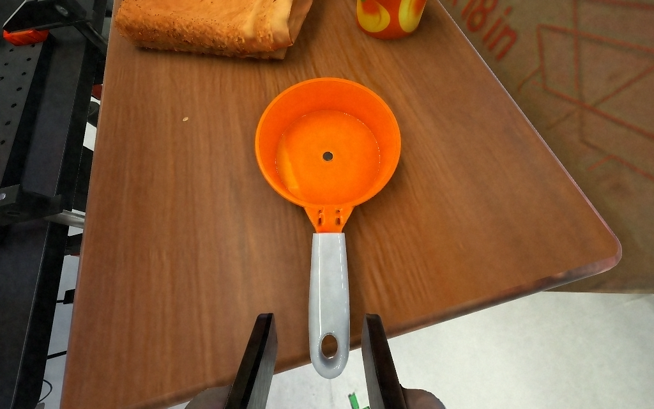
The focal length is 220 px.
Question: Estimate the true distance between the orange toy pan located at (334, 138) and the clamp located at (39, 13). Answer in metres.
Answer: 0.405 metres

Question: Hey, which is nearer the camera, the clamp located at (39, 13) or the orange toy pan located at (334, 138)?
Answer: I'd say the orange toy pan.

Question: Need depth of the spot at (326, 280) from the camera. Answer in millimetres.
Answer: It's 104 millimetres away.

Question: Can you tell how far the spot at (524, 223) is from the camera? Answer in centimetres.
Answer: I'd say 14.4 centimetres.

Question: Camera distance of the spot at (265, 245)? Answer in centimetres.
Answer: That's 14.3 centimetres.

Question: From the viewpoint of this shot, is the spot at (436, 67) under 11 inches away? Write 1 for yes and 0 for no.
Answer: 1

